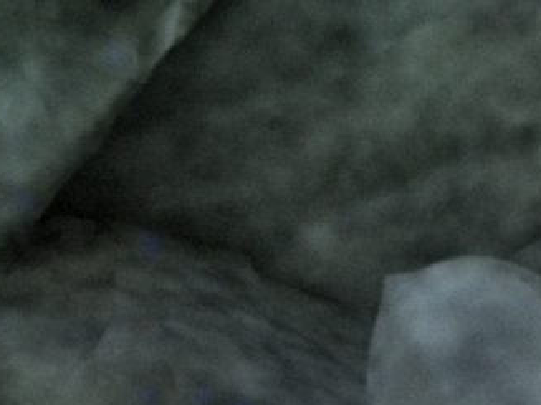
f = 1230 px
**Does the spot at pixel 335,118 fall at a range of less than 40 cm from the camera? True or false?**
true

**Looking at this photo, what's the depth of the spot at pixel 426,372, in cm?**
Maybe 10.0 cm.

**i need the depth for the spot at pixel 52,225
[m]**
Roughly 0.181 m.

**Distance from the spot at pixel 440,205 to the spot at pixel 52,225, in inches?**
About 2.3 in apart.

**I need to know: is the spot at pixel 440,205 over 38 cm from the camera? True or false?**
false

